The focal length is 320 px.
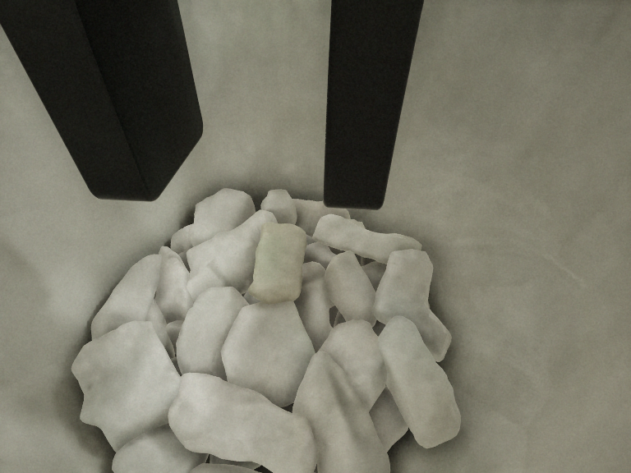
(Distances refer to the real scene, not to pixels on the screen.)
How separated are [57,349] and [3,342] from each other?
0.01 metres

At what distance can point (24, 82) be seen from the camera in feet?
0.22

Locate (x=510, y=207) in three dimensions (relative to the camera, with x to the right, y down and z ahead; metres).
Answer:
(0.046, -0.007, 0.076)

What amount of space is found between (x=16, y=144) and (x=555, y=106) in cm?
10.8

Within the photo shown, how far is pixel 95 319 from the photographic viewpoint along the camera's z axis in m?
0.08

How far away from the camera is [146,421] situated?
0.06 m

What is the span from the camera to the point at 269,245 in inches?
3.27

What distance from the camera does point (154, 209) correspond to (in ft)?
0.34

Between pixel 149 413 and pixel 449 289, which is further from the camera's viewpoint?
pixel 449 289

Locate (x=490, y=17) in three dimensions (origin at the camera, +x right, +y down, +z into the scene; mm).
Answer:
(37, -47, 70)

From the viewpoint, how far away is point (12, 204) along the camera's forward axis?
67 mm

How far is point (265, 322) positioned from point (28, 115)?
6.6cm

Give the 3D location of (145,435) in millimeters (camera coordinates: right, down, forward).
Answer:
(-32, 37, 61)

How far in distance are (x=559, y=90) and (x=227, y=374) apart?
0.09 meters

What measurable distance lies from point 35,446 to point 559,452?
0.08m

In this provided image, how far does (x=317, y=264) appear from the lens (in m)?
0.08

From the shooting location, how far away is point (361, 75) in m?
0.03

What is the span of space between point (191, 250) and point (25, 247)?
0.04 m

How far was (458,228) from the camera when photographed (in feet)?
0.31

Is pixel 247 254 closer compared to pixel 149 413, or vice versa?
pixel 149 413
